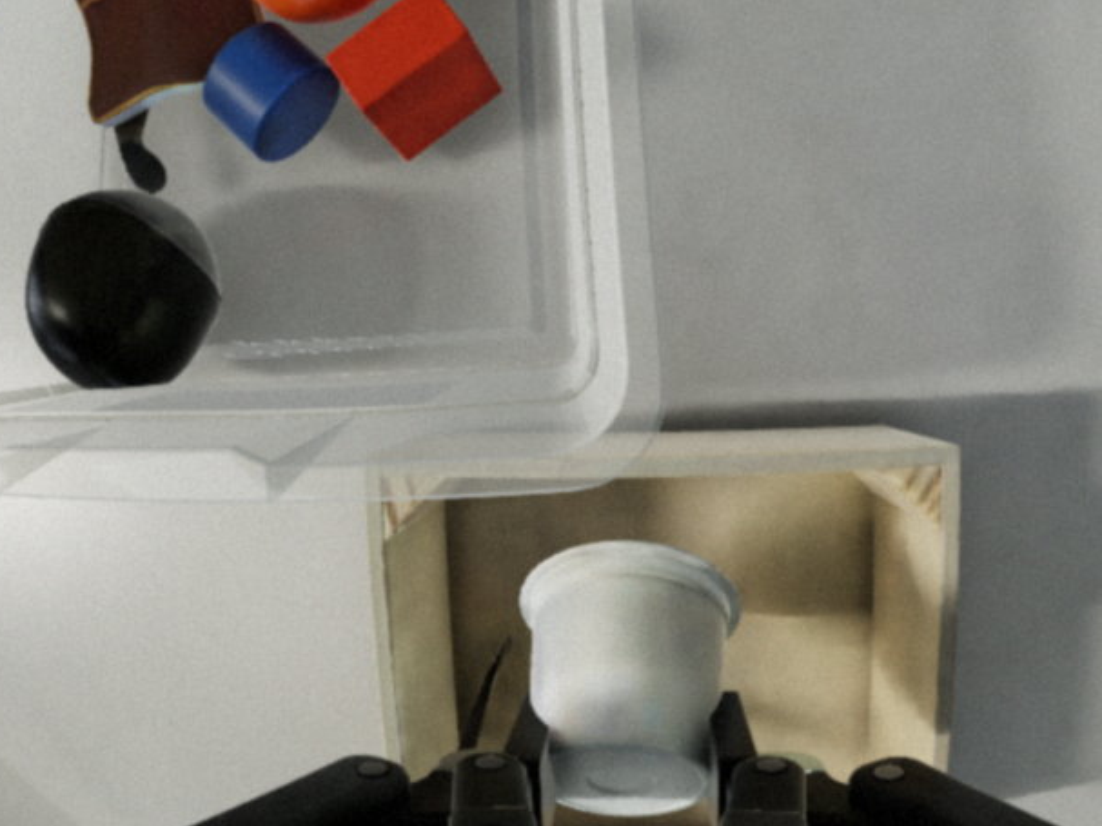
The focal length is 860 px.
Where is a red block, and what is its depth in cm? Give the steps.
Position in the image: (418, 86)
Edges: (361, 112), (468, 32)
Apparent size = sqrt((468 - 361)^2 + (112 - 32)^2) = 134 px
True size: about 3.5 cm
Depth = focal length * true size / apparent size = 860 * 3.5 / 134 = 22.5 cm
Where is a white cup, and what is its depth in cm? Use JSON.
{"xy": [629, 674], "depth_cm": 15.0}
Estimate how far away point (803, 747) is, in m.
0.228
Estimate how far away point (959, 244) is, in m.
0.246
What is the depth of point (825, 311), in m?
0.244
